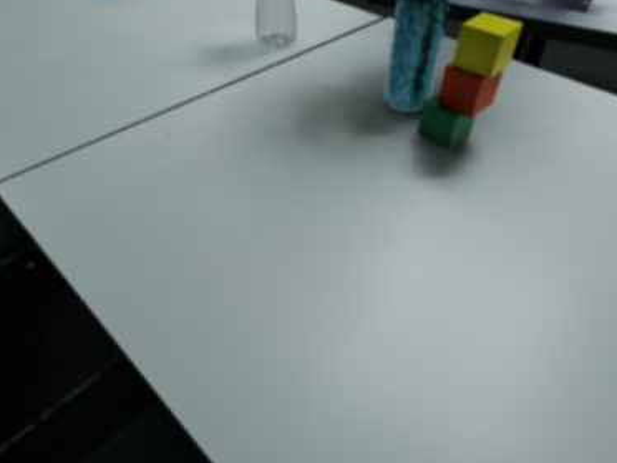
viewer distance to the green block at 443,128: 59 cm.
viewer distance to the red block at 463,85: 55 cm.
viewer distance to the spot at 385,422: 36 cm.
viewer distance to the yellow block at 490,43: 51 cm.
viewer distance to the blue can at 427,34: 59 cm.
viewer distance to the spot at 483,334: 41 cm.
3D distance between the green block at 443,128 and the blue can at 427,34: 12 cm.
the spot at 269,221 range from camera: 51 cm.
